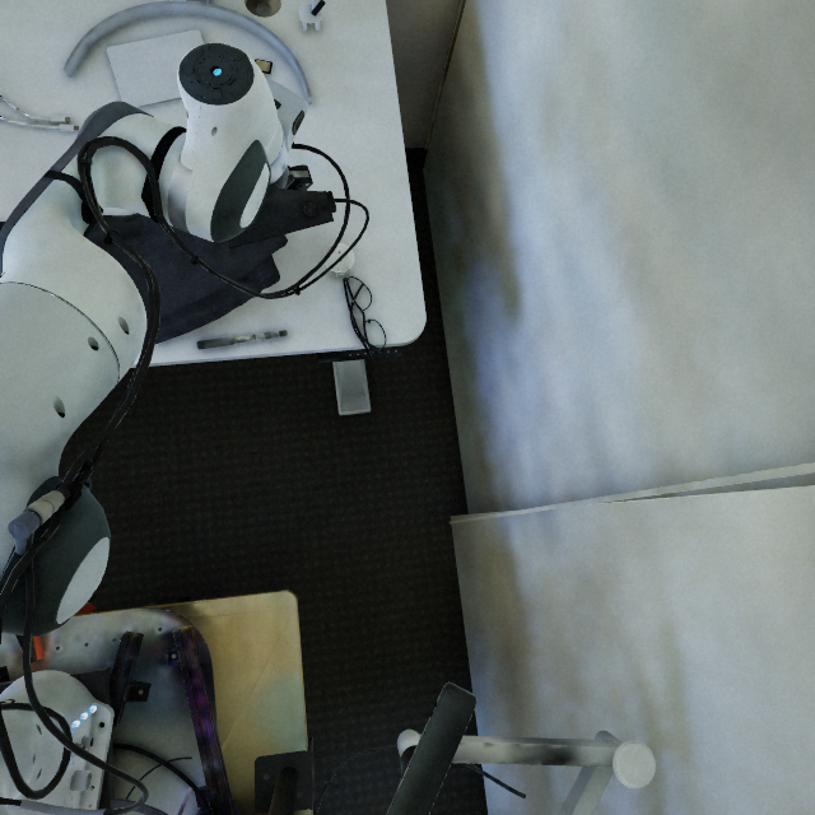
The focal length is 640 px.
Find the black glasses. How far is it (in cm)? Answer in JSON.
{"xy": [376, 335], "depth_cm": 104.9}
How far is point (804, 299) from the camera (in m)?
0.497
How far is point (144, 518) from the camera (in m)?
1.687
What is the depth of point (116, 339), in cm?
48.3
